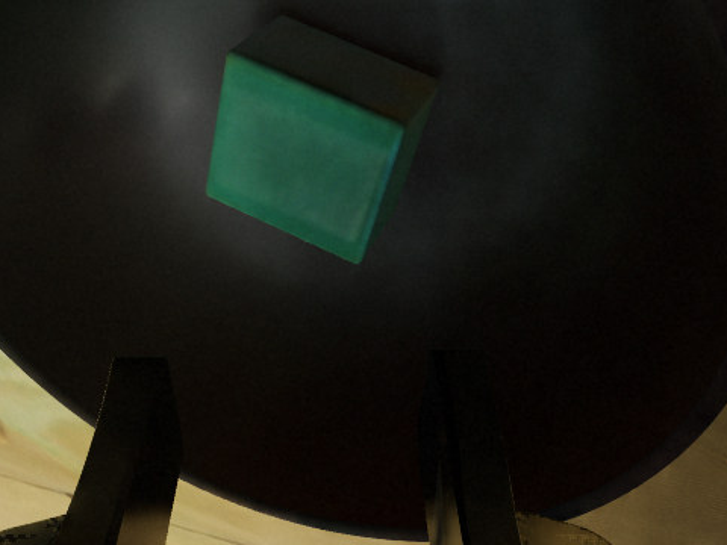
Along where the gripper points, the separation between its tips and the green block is 7 cm.
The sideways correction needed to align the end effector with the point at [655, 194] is 7 cm right.
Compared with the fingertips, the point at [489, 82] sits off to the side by 4 cm right.
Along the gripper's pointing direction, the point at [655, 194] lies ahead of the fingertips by 5 cm.
